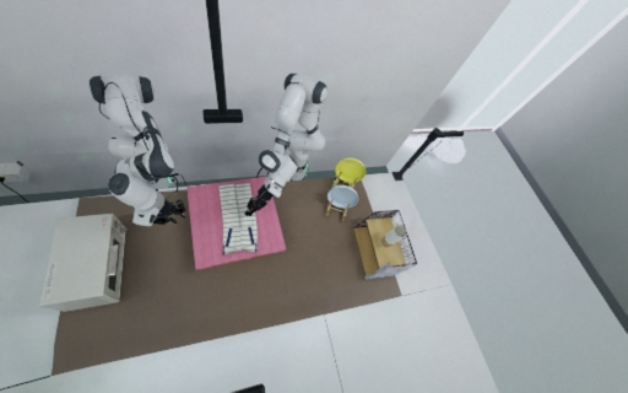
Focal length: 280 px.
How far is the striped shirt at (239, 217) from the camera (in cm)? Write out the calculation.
Physical size ≈ 16.5 cm
Opposite edges: (223, 219), (256, 217)
Apparent size = sqrt((256 - 223)^2 + (219 - 217)^2) = 33 px
Depth = focal length * physical size / apparent size = 280 * 16.5 / 33 = 140.0 cm
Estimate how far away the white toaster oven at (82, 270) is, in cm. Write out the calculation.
Physical size ≈ 38.8 cm
Opposite edges: (78, 309), (88, 214)
Apparent size = sqrt((88 - 78)^2 + (309 - 214)^2) = 96 px
Depth = focal length * physical size / apparent size = 280 * 38.8 / 96 = 113.2 cm
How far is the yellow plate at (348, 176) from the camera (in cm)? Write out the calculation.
Physical size ≈ 18.2 cm
Opposite edges: (335, 170), (365, 170)
Apparent size = 365 - 335 = 30 px
Depth = focal length * physical size / apparent size = 280 * 18.2 / 30 = 169.9 cm
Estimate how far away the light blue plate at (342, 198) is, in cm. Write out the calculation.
Physical size ≈ 17.9 cm
Opposite edges: (327, 197), (357, 197)
Apparent size = 357 - 327 = 30 px
Depth = focal length * physical size / apparent size = 280 * 17.9 / 30 = 167.1 cm
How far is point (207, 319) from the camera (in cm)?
128.2
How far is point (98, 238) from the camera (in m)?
1.167
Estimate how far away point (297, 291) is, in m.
1.427
